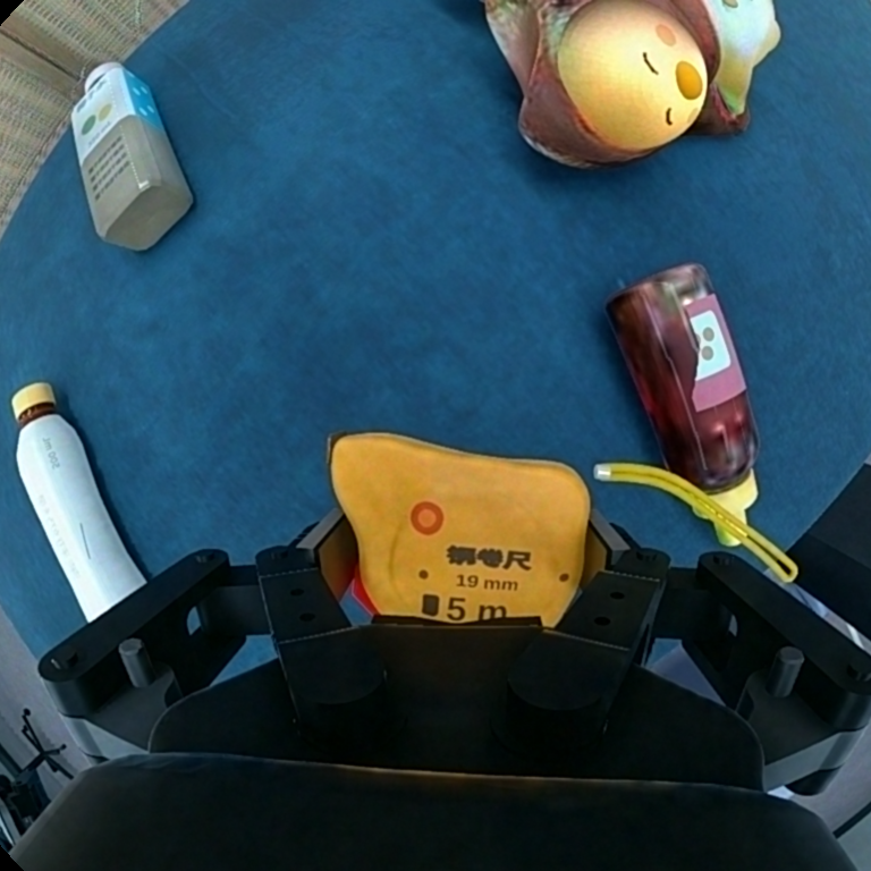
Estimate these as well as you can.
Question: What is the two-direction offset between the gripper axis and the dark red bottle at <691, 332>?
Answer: You'd move 10.4 centimeters right and 7.5 centimeters up.

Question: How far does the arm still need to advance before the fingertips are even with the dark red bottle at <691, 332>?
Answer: The dark red bottle at <691, 332>: 5.2 centimeters.

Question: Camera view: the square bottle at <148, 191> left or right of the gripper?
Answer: For the square bottle at <148, 191>, it's left.

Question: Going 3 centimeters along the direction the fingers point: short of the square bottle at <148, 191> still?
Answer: yes

